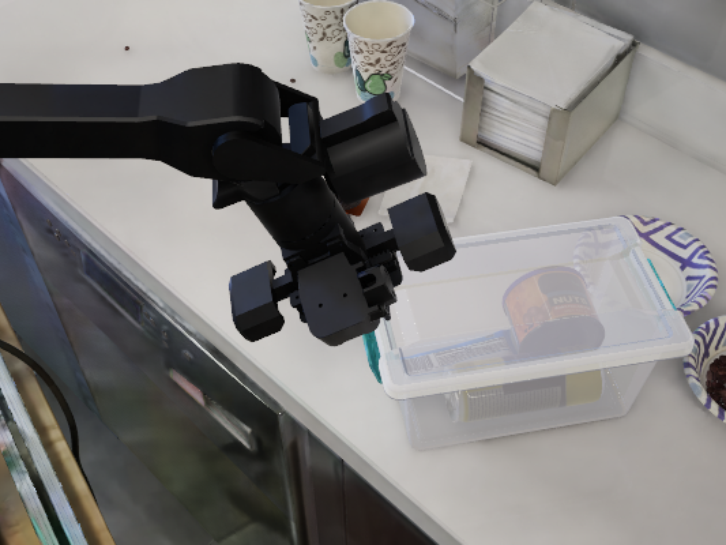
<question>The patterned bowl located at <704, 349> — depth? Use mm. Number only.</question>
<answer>927</answer>
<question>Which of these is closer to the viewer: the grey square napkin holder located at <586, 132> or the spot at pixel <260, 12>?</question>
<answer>grey square napkin holder located at <586, 132></answer>
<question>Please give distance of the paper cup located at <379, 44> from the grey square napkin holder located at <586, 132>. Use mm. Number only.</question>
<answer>273</answer>
